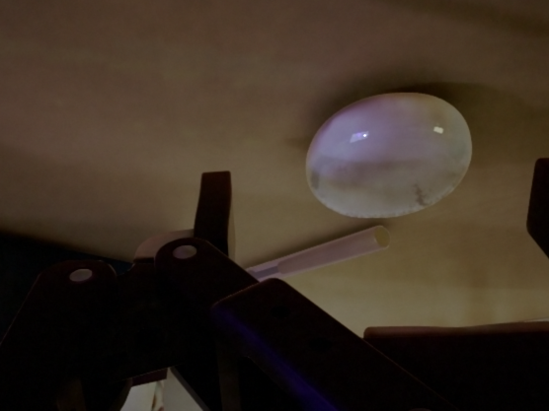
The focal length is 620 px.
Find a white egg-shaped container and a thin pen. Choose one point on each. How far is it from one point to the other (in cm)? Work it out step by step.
White egg-shaped container: pixel (396, 146), depth ≈ 13.5 cm
Thin pen: pixel (377, 239), depth ≈ 25.9 cm
Gap in the image plane ≈ 4.0 cm
Depth gap = 25.9 - 13.5 = 12.4 cm
Total distance = √(gap in the image plane² + depth gap²) = √(4.0² + 12.4²) = 13.0 cm
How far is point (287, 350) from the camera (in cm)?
8.2
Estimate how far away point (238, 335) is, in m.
0.090
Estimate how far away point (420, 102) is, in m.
0.135
